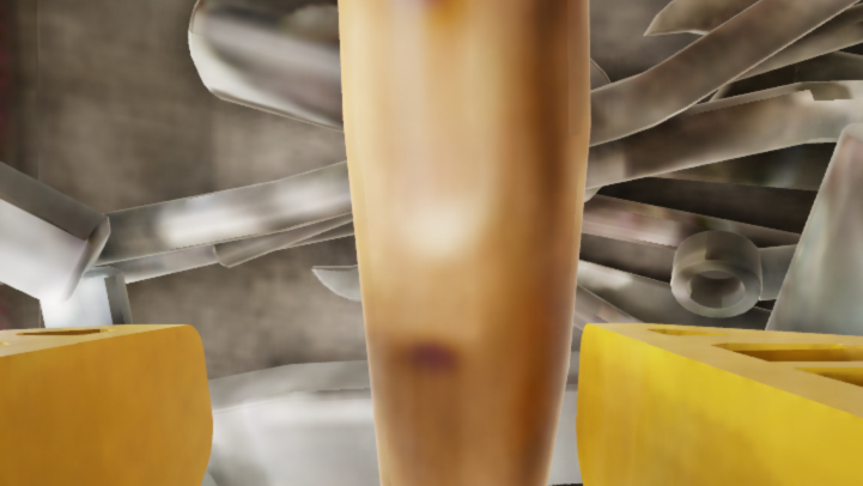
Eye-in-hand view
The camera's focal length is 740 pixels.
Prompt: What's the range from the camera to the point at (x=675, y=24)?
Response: 10 centimetres

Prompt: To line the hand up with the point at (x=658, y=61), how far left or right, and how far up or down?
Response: 4 centimetres right / 3 centimetres up

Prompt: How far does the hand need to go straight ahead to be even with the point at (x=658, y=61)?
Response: 5 centimetres

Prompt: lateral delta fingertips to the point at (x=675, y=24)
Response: 4 centimetres right

